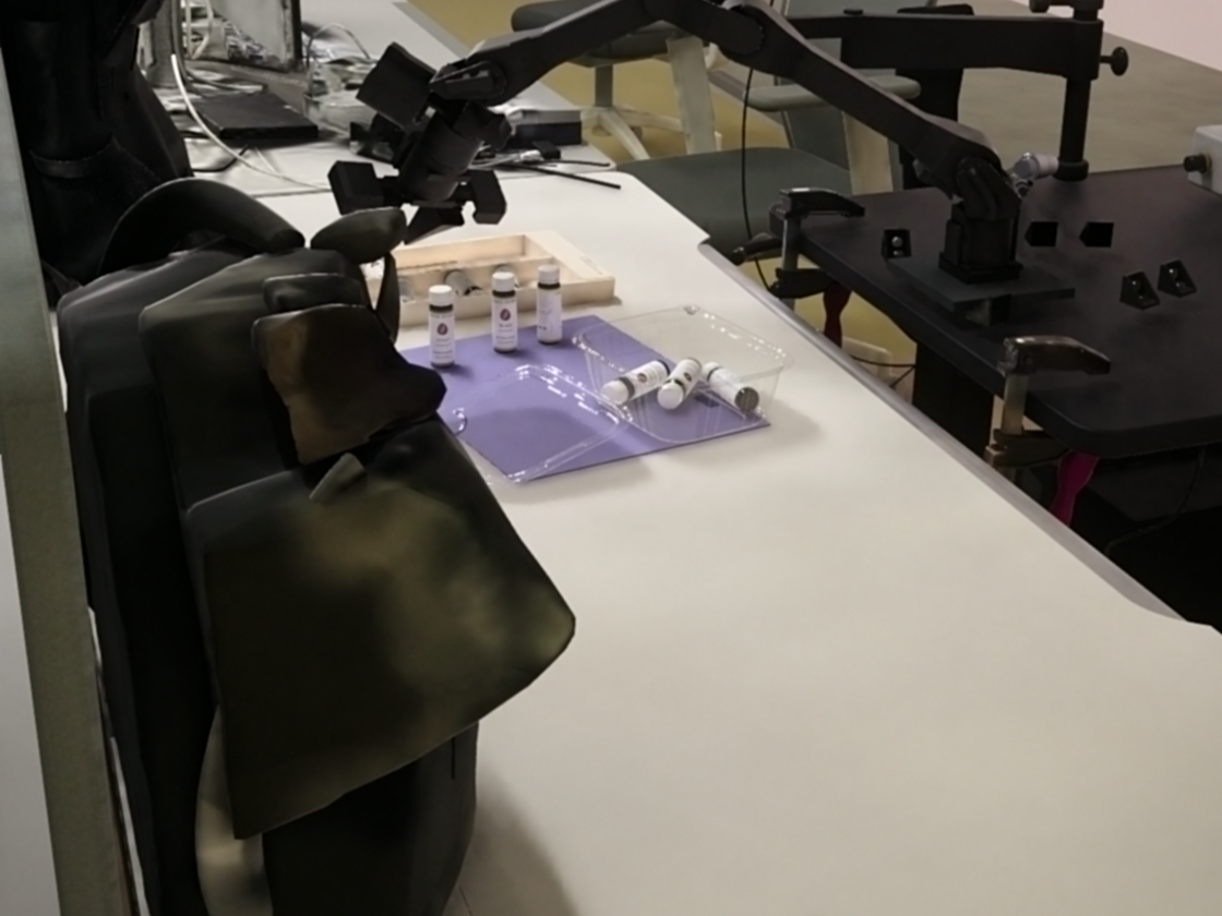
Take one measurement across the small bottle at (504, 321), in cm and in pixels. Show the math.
True size ≈ 6.4 cm
Edges: (504, 291), (504, 354)
Size in pixels = 354 - 291 = 63 px
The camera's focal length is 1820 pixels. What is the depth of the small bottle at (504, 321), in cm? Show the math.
Depth = focal length · true size / size in pixels = 1820 · 6.4 / 63 = 184.9 cm
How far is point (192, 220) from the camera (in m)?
1.05
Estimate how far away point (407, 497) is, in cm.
81.6
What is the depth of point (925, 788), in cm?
112.9
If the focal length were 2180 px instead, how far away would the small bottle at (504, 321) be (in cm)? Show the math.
Depth = focal length · true size / size in pixels = 2180 · 6.4 / 63 = 221.5 cm
